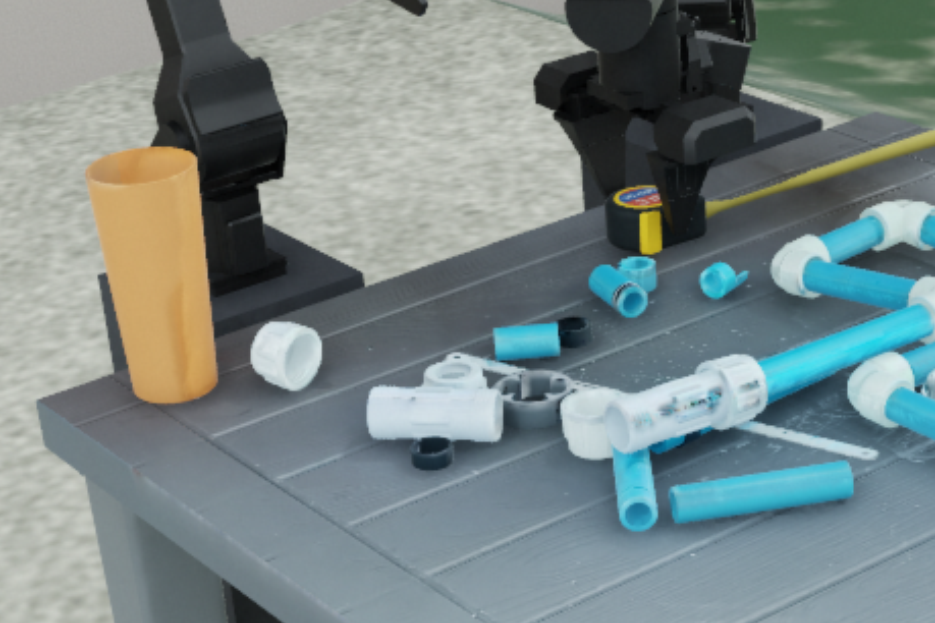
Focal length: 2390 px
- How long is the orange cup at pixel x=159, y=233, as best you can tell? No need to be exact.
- 16 centimetres.
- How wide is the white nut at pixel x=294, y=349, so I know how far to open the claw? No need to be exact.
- 5 centimetres.
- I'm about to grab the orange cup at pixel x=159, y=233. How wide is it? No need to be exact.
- 6 centimetres.
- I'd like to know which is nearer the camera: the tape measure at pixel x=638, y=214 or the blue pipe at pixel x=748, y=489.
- The blue pipe.
